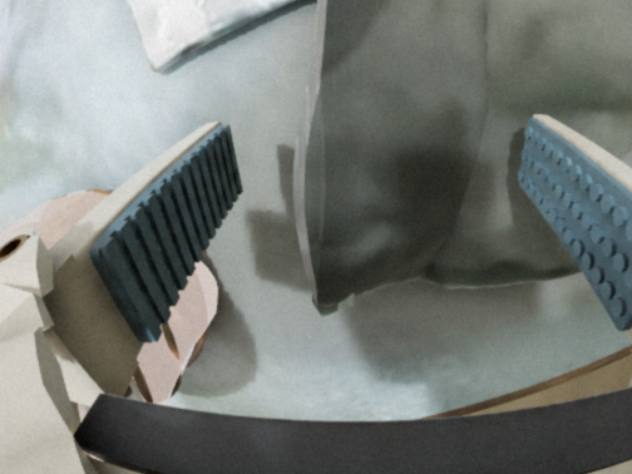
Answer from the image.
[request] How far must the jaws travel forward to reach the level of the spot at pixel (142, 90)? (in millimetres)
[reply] About 33 millimetres.
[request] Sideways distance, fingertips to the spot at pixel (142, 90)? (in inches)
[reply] It comes to 3.7 inches left.
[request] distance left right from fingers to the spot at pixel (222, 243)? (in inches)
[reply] 2.6 inches left, more or less.
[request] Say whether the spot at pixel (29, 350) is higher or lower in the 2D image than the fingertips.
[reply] In the 2D image, the spot at pixel (29, 350) appears lower than the fingertips.
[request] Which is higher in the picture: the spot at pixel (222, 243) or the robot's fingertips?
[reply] In the picture, the robot's fingertips appear higher than the spot at pixel (222, 243).
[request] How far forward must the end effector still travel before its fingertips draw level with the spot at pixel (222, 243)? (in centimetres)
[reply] 2.5 centimetres forward.
